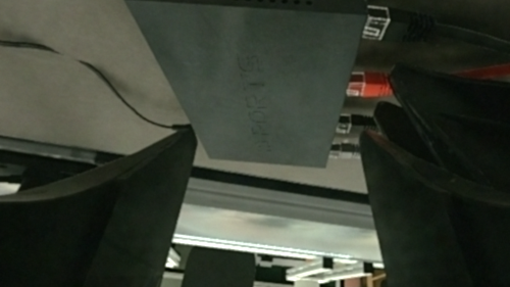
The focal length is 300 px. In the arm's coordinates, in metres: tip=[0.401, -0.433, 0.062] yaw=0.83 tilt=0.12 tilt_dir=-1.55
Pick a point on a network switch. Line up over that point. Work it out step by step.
Network switch: at (284, 81)
Spot straight below the gripper: (281, 82)
Offset right in the picture ≈ 0.001 m
Offset up in the picture ≈ 0.001 m
Picture right, in the arm's axes = (cos(yaw), sin(yaw)) = (cos(0.83), sin(0.83)) = (0.675, 0.738)
Picture up, in the arm's axes = (-sin(yaw), cos(yaw)) = (-0.738, 0.675)
Move = offset right × picture right + offset up × picture up = 0.001 × (0.675, 0.738) + 0.001 × (-0.738, 0.675) = (0.000, 0.001) m
New position = tip + move = (0.401, -0.433) + (0.000, 0.001) = (0.401, -0.432) m
Distance to move = √(0.000² + 0.001²) = 0.001 m
Lined up before the move (within 0.02 m)? 0.001 < 0.02, so yes
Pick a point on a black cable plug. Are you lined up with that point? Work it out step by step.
Black cable plug: at (386, 24)
Spot straight below the gripper: (281, 82)
Offset right in the picture ≈ 0.046 m
Offset up in the picture ≈ 0.038 m
Picture right, in the arm's axes = (cos(yaw), sin(yaw)) = (cos(0.83), sin(0.83)) = (0.675, 0.738)
Picture up, in the arm's axes = (-sin(yaw), cos(yaw)) = (-0.738, 0.675)
Move = offset right × picture right + offset up × picture up = 0.046 × (0.675, 0.738) + 0.038 × (-0.738, 0.675) = (0.003, 0.060) m
New position = tip + move = (0.401, -0.433) + (0.003, 0.060) = (0.404, -0.373) m
Distance to move = √(0.003² + 0.060²) = 0.060 m
Lined up (within 0.02 m)? 0.060 ≥ 0.02, so no
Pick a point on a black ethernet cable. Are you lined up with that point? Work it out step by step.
Black ethernet cable: at (463, 34)
Spot straight below the gripper: (281, 82)
Offset right in the picture ≈ 0.082 m
Offset up in the picture ≈ 0.033 m
Picture right, in the arm's axes = (cos(yaw), sin(yaw)) = (cos(0.83), sin(0.83)) = (0.675, 0.738)
Picture up, in the arm's axes = (-sin(yaw), cos(yaw)) = (-0.738, 0.675)
Move = offset right × picture right + offset up × picture up = 0.082 × (0.675, 0.738) + 0.033 × (-0.738, 0.675) = (0.031, 0.083) m
New position = tip + move = (0.401, -0.433) + (0.031, 0.083) = (0.432, -0.350) m
Distance to move = √(0.031² + 0.083²) = 0.089 m
Lined up (within 0.02 m)? 0.089 ≥ 0.02, so no
